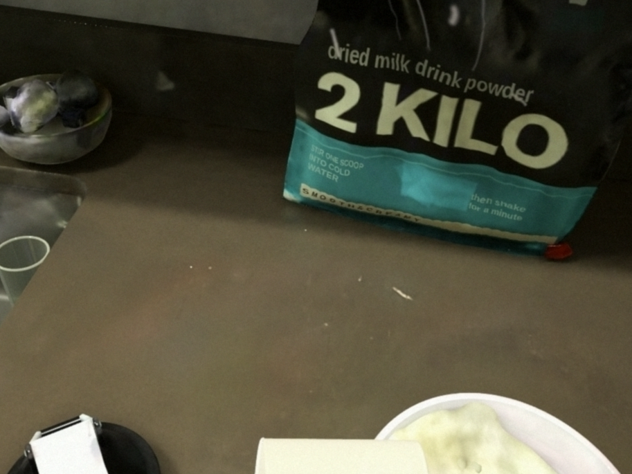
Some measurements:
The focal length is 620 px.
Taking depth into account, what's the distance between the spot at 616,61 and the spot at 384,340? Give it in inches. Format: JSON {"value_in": 11.1}
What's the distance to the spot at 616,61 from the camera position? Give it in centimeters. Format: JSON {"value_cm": 47.1}
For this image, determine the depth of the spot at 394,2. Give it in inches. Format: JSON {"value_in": 19.5}
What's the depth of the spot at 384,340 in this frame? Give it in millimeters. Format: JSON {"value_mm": 505}
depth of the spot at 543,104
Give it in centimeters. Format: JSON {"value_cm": 49.0}
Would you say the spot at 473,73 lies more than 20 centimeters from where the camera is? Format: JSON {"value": true}
